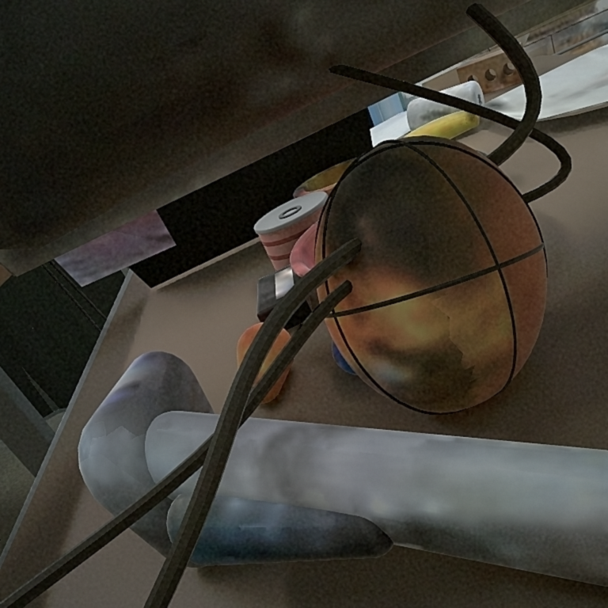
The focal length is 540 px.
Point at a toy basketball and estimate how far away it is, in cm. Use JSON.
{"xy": [463, 222], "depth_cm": 21.6}
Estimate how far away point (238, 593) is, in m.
0.238
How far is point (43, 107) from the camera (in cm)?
23.6
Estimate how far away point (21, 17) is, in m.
0.208
